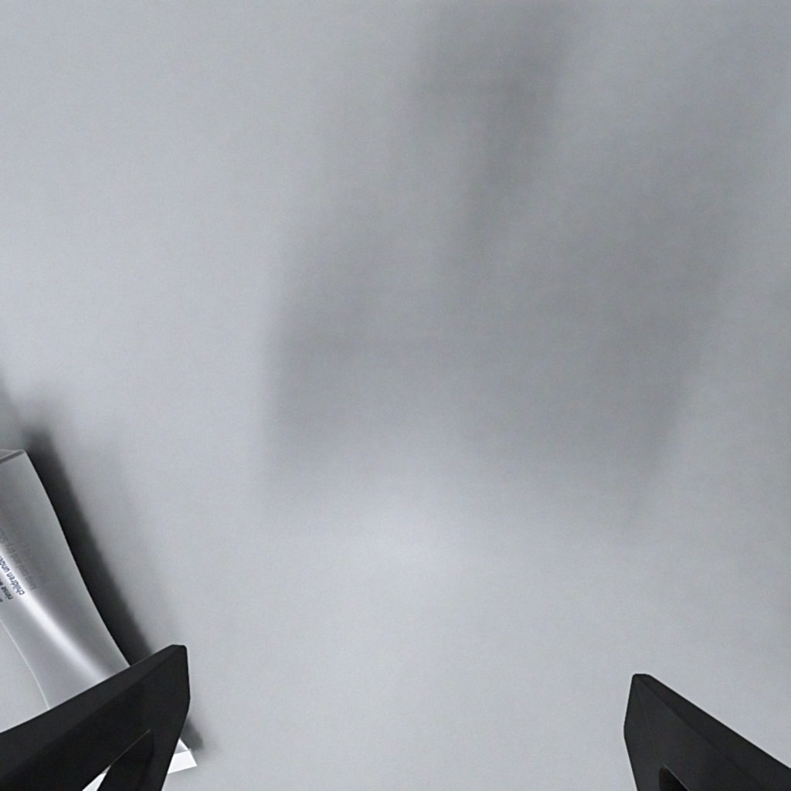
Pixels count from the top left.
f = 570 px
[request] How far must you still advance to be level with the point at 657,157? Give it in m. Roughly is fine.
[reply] about 0.11 metres
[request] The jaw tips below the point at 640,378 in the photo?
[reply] yes
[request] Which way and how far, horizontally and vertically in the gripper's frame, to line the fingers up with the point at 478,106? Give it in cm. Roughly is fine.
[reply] right: 2 centimetres; up: 13 centimetres
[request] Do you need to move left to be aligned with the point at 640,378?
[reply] no
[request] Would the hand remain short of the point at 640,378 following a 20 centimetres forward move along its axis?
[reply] no
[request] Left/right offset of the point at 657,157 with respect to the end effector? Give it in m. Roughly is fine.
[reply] right: 0.08 metres
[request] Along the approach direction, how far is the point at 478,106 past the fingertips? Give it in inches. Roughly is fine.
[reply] about 5 inches
